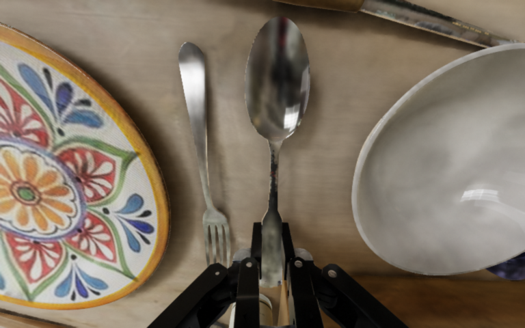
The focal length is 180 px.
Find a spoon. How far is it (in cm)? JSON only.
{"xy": [287, 91], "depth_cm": 11.9}
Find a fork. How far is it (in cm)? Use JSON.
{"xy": [191, 82], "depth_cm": 13.6}
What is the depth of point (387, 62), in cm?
13.5
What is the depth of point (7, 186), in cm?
16.1
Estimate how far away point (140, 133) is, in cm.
13.5
